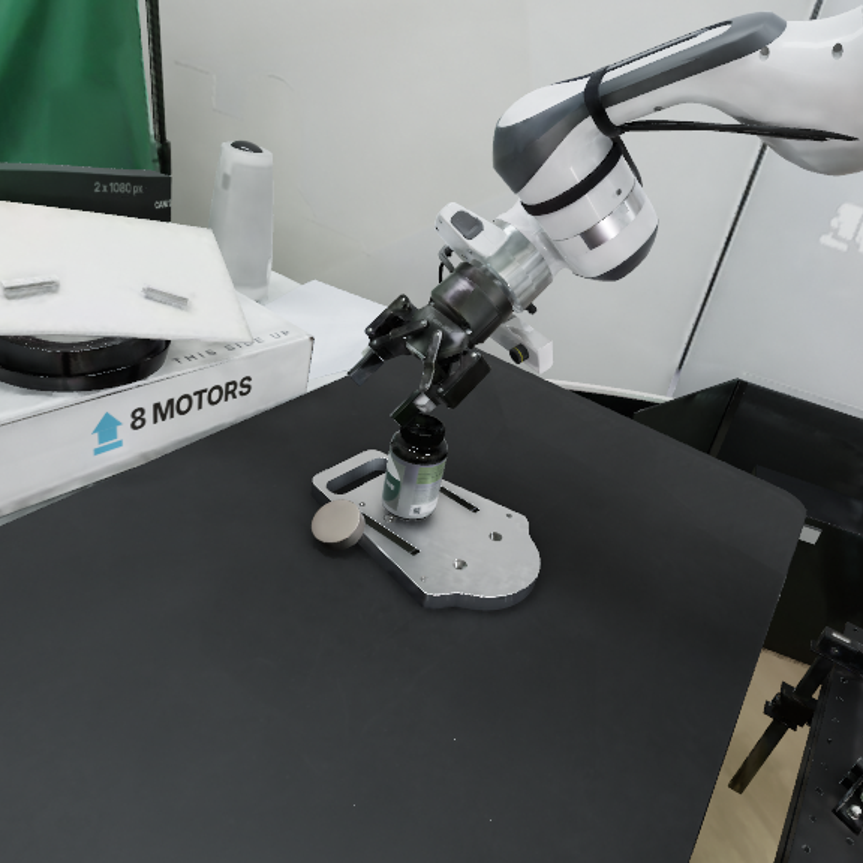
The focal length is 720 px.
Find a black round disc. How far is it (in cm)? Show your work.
Location: (140, 355)
Edges: (61, 392), (62, 341)
Size in pixels = √((62 − 61)² + (392 − 341)²) = 51 px
Physical size ≈ 5.3 cm
Depth = focal length × physical size / size in pixels = 720 × 5.3 / 51 = 74.8 cm
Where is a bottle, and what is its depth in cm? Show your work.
Location: (424, 454)
Edges: (403, 519), (426, 413)
Size in pixels = √((426 − 403)² + (519 − 413)²) = 108 px
Physical size ≈ 12.2 cm
Depth = focal length × physical size / size in pixels = 720 × 12.2 / 108 = 81.3 cm
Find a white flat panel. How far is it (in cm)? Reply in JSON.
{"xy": [9, 268], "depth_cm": 76.6}
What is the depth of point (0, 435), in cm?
71.0
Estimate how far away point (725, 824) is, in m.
1.44
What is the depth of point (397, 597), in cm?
74.9
